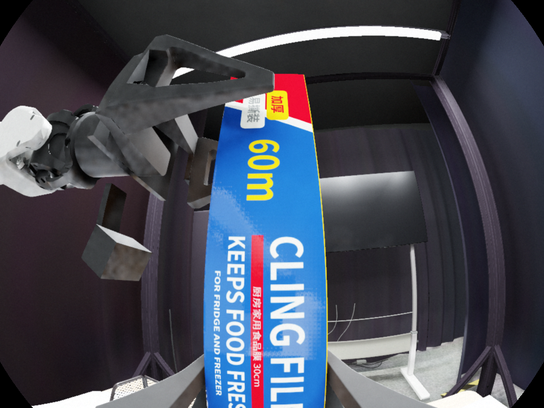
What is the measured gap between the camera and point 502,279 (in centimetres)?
61.2

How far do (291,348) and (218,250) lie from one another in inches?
1.96

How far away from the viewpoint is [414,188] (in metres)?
1.398

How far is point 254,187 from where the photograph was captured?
3.79 inches

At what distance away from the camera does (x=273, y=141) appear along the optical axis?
0.106m

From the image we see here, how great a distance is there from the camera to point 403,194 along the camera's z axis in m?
1.411

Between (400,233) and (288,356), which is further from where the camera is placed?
(400,233)

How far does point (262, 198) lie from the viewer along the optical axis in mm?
94

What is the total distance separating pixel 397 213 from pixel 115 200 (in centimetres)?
162.3

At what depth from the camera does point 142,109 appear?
7.8cm

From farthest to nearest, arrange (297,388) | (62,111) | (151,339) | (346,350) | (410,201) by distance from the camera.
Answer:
(410,201), (346,350), (151,339), (62,111), (297,388)

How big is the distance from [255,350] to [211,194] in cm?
6.9

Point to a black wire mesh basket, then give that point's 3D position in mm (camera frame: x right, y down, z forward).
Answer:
(122, 382), at (-170, 203, 144)

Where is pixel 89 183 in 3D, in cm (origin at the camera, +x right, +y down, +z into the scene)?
(-15.8, -1.8, 14.1)

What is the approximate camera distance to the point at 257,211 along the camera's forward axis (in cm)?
9.2

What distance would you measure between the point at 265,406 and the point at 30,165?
252mm

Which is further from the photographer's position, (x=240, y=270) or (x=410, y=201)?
(x=410, y=201)

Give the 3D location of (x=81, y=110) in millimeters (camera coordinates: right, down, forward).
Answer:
(-189, -93, 140)
